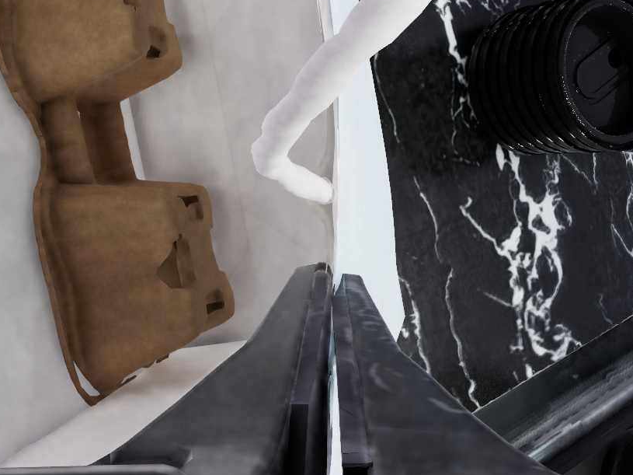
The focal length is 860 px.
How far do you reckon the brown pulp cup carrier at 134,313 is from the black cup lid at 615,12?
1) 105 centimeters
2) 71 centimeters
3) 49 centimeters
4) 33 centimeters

4

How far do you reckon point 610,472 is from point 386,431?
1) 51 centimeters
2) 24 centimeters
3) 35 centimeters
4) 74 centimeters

1

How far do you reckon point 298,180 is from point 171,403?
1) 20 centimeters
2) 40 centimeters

1

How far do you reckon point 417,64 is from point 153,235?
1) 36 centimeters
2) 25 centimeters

2

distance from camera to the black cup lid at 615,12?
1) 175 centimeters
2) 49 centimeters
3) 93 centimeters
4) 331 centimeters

2

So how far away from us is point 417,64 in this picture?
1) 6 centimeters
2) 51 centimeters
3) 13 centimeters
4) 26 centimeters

2

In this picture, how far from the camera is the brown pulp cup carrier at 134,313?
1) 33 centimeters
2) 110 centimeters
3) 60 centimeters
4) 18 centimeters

1

